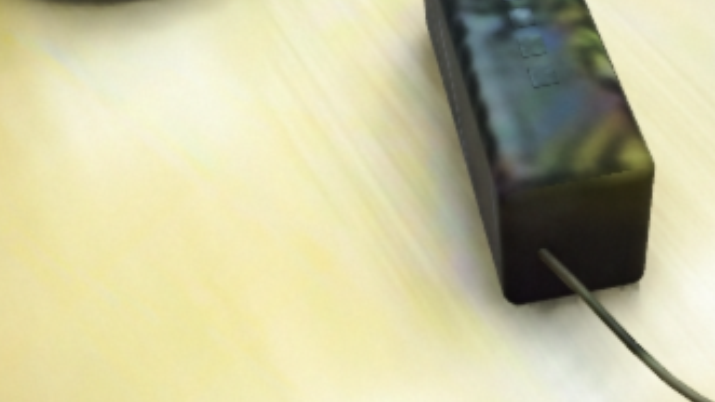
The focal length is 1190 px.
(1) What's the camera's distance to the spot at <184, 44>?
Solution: 625 millimetres
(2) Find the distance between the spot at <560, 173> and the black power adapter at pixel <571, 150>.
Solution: 12 millimetres
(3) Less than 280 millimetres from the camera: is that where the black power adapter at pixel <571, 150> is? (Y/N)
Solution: N
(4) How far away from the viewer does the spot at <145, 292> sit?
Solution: 517 millimetres
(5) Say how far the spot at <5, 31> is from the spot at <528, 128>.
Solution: 329 millimetres
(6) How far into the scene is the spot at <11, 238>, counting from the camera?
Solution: 548 millimetres
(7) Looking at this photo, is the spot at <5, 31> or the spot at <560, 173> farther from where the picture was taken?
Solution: the spot at <5, 31>
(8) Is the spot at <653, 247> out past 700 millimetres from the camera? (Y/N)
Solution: N
